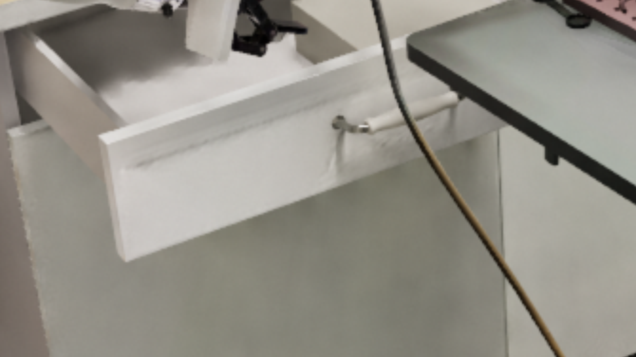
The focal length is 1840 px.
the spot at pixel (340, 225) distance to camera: 2.2 m
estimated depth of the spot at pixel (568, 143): 1.5 m
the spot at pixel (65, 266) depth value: 2.0 m
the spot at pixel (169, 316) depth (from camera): 2.1 m
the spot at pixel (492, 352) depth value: 2.4 m
